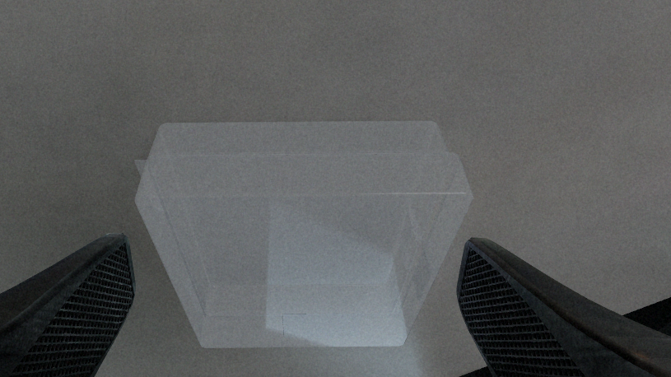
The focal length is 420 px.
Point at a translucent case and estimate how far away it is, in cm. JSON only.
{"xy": [207, 198], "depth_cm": 10.9}
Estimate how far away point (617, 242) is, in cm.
18.4
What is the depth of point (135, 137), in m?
0.14
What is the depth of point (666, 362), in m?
0.06
